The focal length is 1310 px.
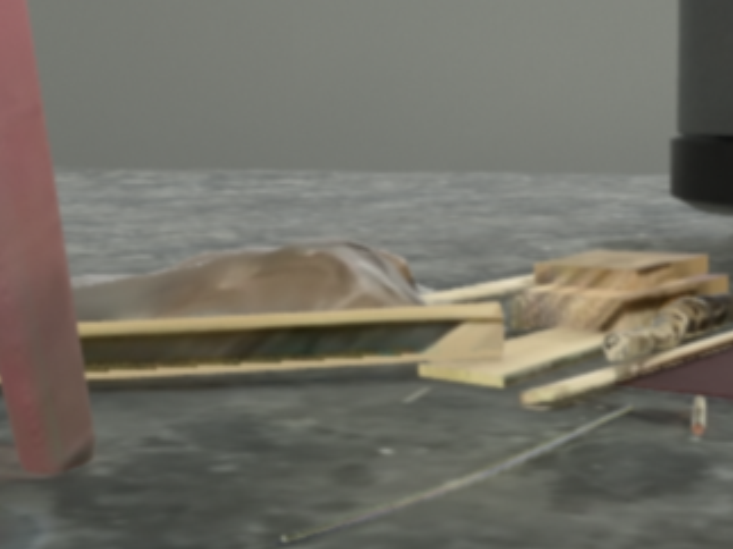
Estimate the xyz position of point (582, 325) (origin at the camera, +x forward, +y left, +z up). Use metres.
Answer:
(0.690, -0.114, -0.027)

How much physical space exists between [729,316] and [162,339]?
1.057ft

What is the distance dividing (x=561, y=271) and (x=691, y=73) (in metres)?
0.240

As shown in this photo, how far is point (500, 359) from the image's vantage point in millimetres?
618

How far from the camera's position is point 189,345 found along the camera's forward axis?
600mm

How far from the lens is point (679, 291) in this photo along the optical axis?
71.2 centimetres

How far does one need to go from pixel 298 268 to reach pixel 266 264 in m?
0.021

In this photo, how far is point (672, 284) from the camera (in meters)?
0.719

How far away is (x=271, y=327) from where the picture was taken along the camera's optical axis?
0.604 metres

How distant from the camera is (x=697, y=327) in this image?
0.690 m

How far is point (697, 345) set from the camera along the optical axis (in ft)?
2.052

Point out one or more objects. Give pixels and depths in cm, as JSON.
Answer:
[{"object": "wood offcut", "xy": [597, 271], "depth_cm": 71.1}, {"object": "pale wood board", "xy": [548, 355], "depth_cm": 62.6}, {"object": "long narrow wooden strip", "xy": [155, 336], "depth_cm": 60.1}]

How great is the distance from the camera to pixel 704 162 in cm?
86.1

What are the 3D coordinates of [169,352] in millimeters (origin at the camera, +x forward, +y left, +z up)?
(600, 88, -35)
